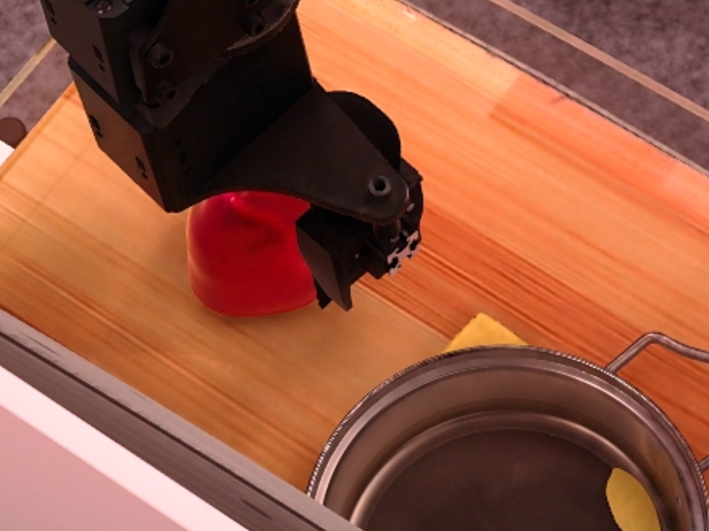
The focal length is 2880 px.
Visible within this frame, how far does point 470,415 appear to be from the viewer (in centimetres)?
75.4

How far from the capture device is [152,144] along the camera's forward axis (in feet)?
2.065

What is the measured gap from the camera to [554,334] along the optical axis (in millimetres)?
773

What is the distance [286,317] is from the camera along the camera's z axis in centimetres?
78.2

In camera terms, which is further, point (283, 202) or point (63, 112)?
point (63, 112)

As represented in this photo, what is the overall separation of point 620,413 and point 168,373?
12.7cm

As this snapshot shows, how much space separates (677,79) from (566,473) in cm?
77.4

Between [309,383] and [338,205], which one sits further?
[309,383]

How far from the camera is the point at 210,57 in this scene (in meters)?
0.609

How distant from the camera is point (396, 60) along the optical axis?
2.677ft

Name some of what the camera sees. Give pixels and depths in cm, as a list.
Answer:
- yellow rag [638,525]: 73.7 cm
- silver metal pot [453,425]: 75.3 cm

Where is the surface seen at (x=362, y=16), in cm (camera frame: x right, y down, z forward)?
(0.2, -7.1, 82.3)

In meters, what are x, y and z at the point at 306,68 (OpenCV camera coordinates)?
(-0.011, -0.045, 0.659)

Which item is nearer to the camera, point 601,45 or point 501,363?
point 501,363

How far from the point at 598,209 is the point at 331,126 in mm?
147

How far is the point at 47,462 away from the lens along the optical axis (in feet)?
1.084

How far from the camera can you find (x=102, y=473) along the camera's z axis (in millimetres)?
318
